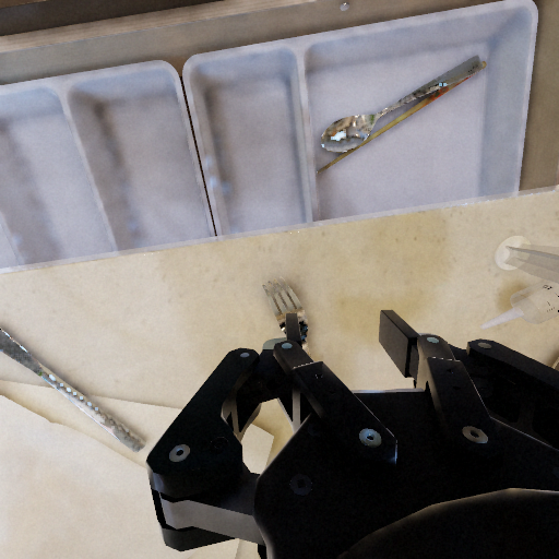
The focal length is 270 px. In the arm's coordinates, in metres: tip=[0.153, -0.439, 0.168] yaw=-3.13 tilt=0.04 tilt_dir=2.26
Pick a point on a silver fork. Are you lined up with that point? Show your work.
Silver fork: pixel (305, 330)
Spot straight below the gripper: (318, 287)
Gap right in the picture ≈ -0.012 m
Gap up in the picture ≈ -0.037 m
Picture right, in the arm's axes = (cos(yaw), sin(yaw)) = (cos(-3.13), sin(-3.13)) = (-1.000, -0.012)
Picture up, in the arm's axes = (-sin(yaw), cos(yaw)) = (0.012, -1.000)
Move = gap right × picture right + gap up × picture up = -0.012 × (-1.000, -0.012) + (-0.037) × (0.012, -1.000) = (0.012, 0.037) m
Goal = tip + move = (0.153, -0.439) + (0.012, 0.037) = (0.165, -0.402) m
Distance to move = √(0.012² + 0.037²) = 0.039 m
Lined up (within 0.02 m)? 0.039 ≥ 0.02, so no
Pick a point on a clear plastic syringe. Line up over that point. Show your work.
Clear plastic syringe: pixel (535, 301)
Spot straight below the gripper: (318, 287)
Gap right in the picture ≈ 0.171 m
Gap up in the picture ≈ -0.012 m
Picture right, in the arm's axes = (cos(yaw), sin(yaw)) = (cos(-3.13), sin(-3.13)) = (-1.000, -0.012)
Picture up, in the arm's axes = (-sin(yaw), cos(yaw)) = (0.012, -1.000)
Move = gap right × picture right + gap up × picture up = 0.171 × (-1.000, -0.012) + (-0.012) × (0.012, -1.000) = (-0.171, 0.010) m
Goal = tip + move = (0.153, -0.439) + (-0.171, 0.010) = (-0.018, -0.429) m
Distance to move = √((-0.171)² + 0.010²) = 0.171 m
Lined up already (within 0.02 m)? 0.171 ≥ 0.02, so no
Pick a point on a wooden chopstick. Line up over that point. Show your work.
Wooden chopstick: pixel (442, 92)
Spot straight below the gripper: (318, 287)
Gap right in the picture ≈ 0.173 m
Gap up in the picture ≈ 0.187 m
Picture right, in the arm's axes = (cos(yaw), sin(yaw)) = (cos(-3.13), sin(-3.13)) = (-1.000, -0.012)
Picture up, in the arm's axes = (-sin(yaw), cos(yaw)) = (0.012, -1.000)
Move = gap right × picture right + gap up × picture up = 0.173 × (-1.000, -0.012) + 0.187 × (0.012, -1.000) = (-0.171, -0.189) m
Goal = tip + move = (0.153, -0.439) + (-0.171, -0.189) = (-0.018, -0.628) m
Distance to move = √((-0.171)² + (-0.189)²) = 0.255 m
Lined up already (within 0.02 m)? 0.255 ≥ 0.02, so no
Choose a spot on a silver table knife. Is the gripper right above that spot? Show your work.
Silver table knife: pixel (94, 412)
Spot straight below the gripper: (318, 287)
Gap right in the picture ≈ -0.212 m
Gap up in the picture ≈ -0.112 m
Picture right, in the arm's axes = (cos(yaw), sin(yaw)) = (cos(-3.13), sin(-3.13)) = (-1.000, -0.012)
Picture up, in the arm's axes = (-sin(yaw), cos(yaw)) = (0.012, -1.000)
Move = gap right × picture right + gap up × picture up = -0.212 × (-1.000, -0.012) + (-0.112) × (0.012, -1.000) = (0.211, 0.115) m
Goal = tip + move = (0.153, -0.439) + (0.211, 0.115) = (0.364, -0.324) m
Distance to move = √(0.211² + 0.115²) = 0.240 m
Lined up (within 0.02 m)? 0.240 ≥ 0.02, so no
